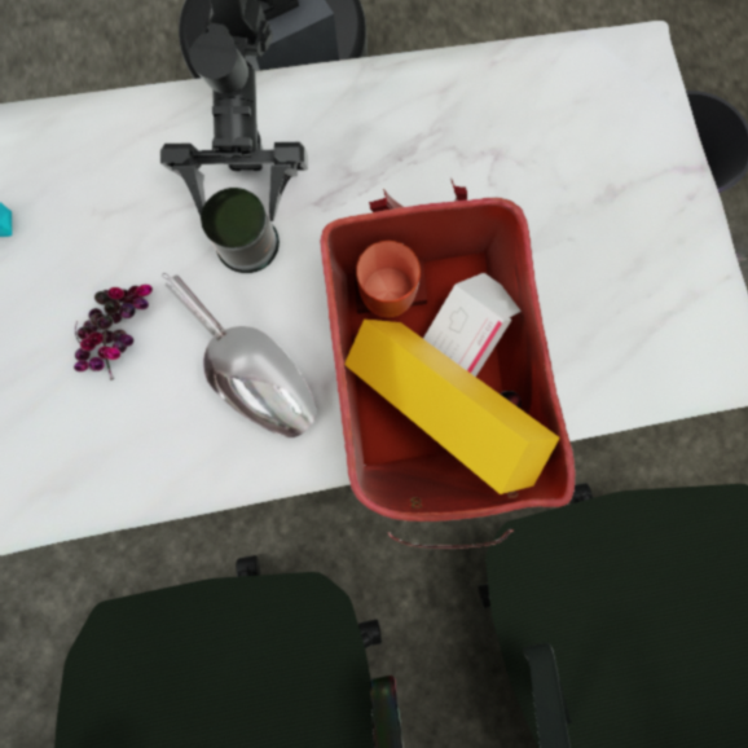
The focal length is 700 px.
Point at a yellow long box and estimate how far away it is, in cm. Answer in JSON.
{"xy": [515, 445], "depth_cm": 75.1}
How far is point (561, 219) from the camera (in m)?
1.037
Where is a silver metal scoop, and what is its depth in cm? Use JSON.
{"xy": [264, 388], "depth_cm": 96.2}
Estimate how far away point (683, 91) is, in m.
1.092
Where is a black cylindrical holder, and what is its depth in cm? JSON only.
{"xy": [253, 247], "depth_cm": 93.0}
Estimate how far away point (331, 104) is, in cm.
106.6
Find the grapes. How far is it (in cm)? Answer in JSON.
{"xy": [91, 331], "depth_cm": 94.4}
